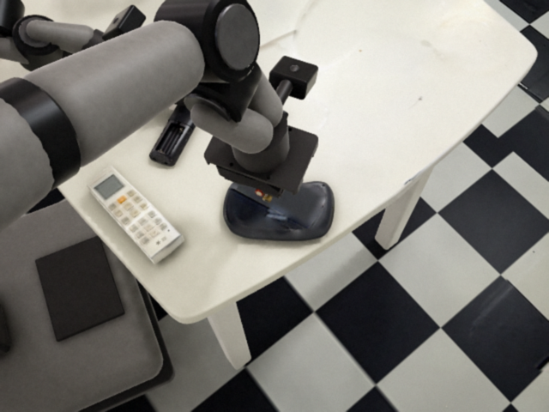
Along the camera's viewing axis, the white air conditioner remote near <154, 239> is 0.67 m out.
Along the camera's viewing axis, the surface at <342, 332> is 1.37 m out.
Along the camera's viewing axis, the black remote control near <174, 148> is 0.73 m out.
